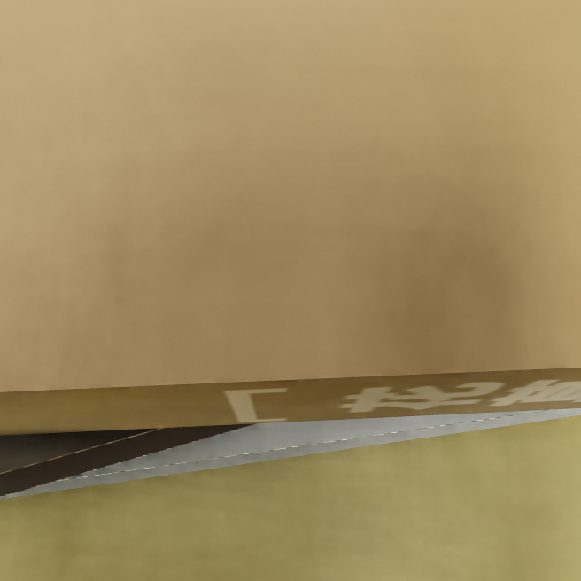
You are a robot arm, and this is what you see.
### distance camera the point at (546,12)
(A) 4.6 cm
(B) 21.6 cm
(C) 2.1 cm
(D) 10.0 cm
(D) 10.0 cm

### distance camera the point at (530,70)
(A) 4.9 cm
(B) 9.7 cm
(B) 9.7 cm

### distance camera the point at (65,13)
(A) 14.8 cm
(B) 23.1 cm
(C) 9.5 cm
(C) 9.5 cm

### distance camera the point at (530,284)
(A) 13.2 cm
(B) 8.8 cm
(B) 8.8 cm

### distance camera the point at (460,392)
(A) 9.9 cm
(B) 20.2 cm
(A) 9.9 cm

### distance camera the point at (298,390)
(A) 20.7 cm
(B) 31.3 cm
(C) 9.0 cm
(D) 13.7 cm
(C) 9.0 cm

